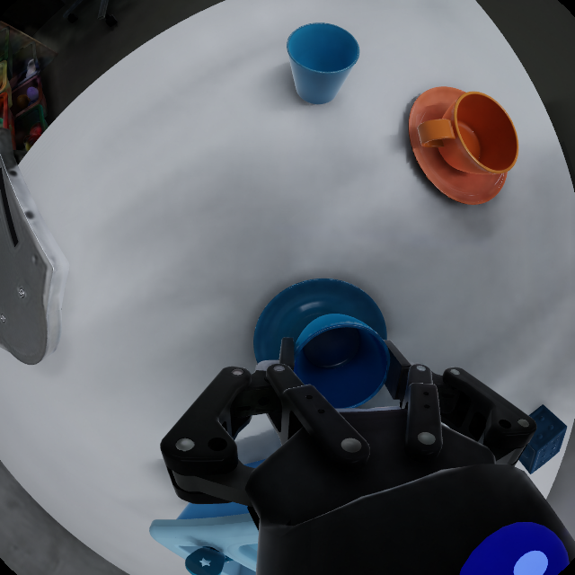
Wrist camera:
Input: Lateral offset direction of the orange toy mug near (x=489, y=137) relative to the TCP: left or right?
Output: right
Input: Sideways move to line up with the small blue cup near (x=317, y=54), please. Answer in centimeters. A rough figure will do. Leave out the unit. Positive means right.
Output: -1
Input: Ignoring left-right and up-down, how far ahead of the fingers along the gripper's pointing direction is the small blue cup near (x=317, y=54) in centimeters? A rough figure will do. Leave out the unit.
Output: 1
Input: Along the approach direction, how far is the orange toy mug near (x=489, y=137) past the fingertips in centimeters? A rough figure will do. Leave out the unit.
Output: 1
